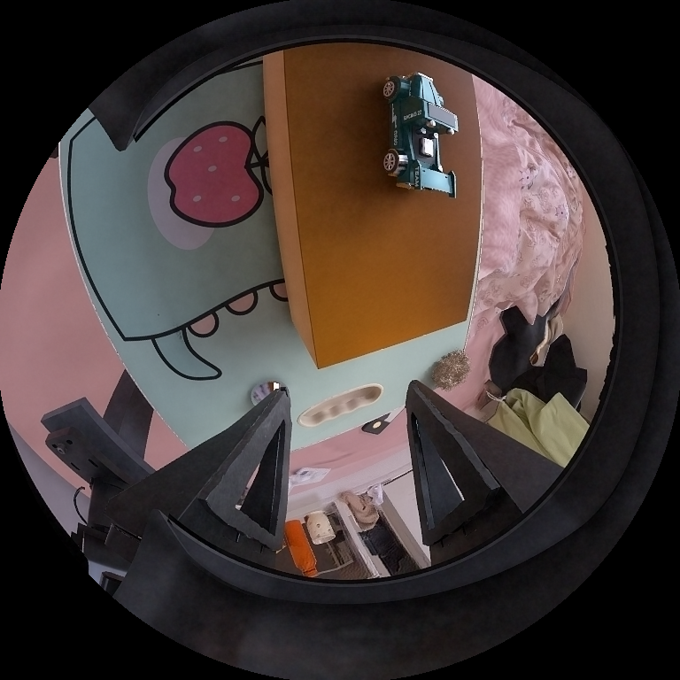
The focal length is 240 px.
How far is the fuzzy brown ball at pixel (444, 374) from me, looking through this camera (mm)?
292 mm
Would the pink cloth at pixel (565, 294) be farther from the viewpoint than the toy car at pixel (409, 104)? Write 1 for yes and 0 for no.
1
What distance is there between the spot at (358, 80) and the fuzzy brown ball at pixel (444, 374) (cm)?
31.2 cm
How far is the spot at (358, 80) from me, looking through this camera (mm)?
62 mm
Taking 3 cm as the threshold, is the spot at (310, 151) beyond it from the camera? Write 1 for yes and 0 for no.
1
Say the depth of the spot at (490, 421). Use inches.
32.9 in
